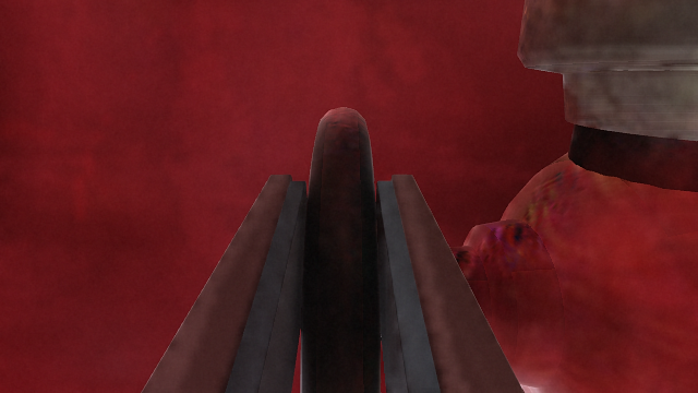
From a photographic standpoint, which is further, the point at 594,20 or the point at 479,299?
the point at 479,299

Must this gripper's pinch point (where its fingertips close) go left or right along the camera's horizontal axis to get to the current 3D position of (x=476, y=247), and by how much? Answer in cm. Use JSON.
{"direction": "right", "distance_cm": 4.2}

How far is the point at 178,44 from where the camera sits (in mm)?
203

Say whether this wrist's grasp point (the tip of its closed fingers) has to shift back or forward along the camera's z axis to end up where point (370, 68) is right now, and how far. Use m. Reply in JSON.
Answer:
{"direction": "forward", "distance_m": 0.132}

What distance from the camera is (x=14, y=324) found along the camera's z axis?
0.240 m

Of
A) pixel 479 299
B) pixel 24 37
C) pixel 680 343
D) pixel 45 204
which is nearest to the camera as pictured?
pixel 680 343

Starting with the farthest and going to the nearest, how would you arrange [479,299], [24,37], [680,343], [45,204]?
[45,204] > [24,37] > [479,299] > [680,343]

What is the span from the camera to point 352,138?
0.077 metres

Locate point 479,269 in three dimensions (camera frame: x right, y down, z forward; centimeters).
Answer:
(3.8, 2.1, 10.4)

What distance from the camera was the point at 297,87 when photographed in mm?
208

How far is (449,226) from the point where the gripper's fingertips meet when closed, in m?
0.167

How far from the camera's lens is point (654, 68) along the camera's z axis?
0.242 feet

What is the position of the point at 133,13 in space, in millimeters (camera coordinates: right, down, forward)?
(-122, -103, 199)

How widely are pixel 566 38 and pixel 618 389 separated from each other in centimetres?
8.1

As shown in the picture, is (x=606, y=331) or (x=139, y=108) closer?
(x=606, y=331)

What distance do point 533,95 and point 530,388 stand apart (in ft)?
0.542

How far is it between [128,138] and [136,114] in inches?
0.62

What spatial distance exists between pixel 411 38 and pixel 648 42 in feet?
0.493

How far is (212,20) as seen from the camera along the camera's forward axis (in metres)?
0.200

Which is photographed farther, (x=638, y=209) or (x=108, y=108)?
(x=108, y=108)

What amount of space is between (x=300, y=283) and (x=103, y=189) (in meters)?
0.216

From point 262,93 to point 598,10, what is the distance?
0.562ft

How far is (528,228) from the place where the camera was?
0.106m

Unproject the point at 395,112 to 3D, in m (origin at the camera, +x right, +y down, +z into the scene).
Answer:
(0.028, -0.050, 0.211)

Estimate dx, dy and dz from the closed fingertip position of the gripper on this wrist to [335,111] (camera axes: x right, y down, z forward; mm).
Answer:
(-2, -28, 18)

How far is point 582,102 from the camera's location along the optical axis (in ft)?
0.319

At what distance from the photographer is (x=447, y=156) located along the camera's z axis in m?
0.217
